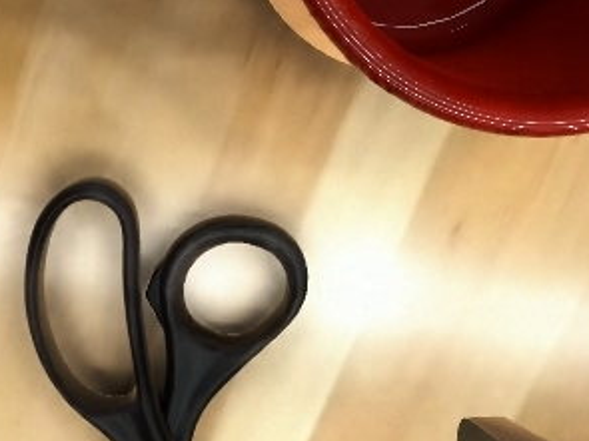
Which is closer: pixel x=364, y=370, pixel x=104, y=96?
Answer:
pixel x=104, y=96
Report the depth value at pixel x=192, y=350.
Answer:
202 mm
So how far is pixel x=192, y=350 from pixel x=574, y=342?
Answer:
105 mm
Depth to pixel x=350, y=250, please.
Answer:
213 mm
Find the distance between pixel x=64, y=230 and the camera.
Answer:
199 mm
